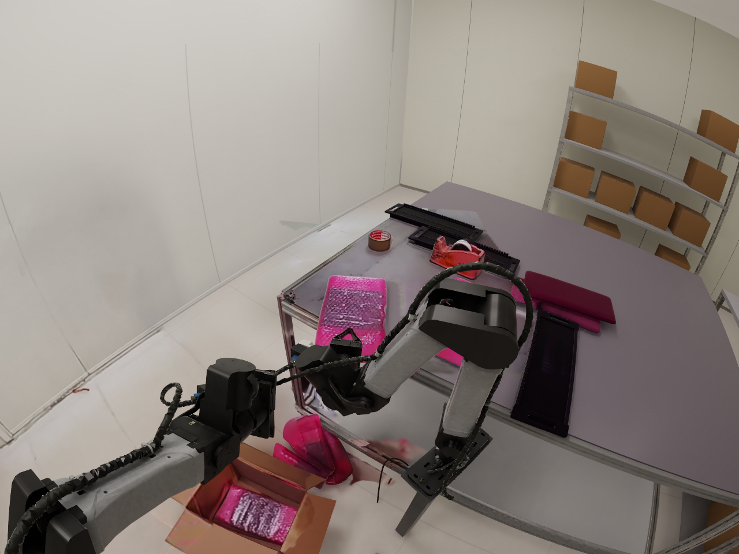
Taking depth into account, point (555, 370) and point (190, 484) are 88.3 cm apart.
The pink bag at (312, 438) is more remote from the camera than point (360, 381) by 76.5 cm.
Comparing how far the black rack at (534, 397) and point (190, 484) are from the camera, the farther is the black rack at (534, 397).
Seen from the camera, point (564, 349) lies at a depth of 86.9 cm.
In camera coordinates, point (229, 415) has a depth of 37.3 cm.
